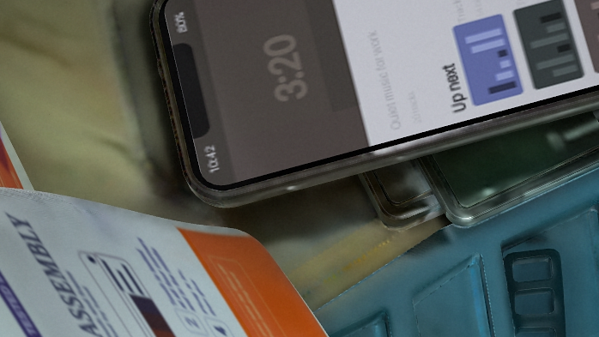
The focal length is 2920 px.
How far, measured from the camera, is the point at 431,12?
28.33 inches

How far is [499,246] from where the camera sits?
2.319ft

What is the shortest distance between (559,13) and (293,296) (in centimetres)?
9.9

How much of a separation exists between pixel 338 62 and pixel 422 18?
0.077 feet

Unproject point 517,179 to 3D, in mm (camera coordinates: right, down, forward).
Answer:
(53, 3, 710)

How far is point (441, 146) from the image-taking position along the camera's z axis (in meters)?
0.71

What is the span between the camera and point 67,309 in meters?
0.59

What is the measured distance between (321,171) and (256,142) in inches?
0.72

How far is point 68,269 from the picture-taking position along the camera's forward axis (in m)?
0.61

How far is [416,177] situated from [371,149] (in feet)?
0.05

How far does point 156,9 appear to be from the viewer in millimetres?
731

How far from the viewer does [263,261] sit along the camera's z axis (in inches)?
26.92

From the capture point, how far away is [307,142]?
2.335 ft

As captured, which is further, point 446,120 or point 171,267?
point 446,120

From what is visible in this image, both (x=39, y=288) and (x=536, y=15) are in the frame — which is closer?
(x=39, y=288)

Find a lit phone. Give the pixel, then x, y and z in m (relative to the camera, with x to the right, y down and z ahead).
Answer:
(549, 35), at (0.061, -0.032, 0.712)

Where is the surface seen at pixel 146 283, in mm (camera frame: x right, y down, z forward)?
(-33, 25, 630)
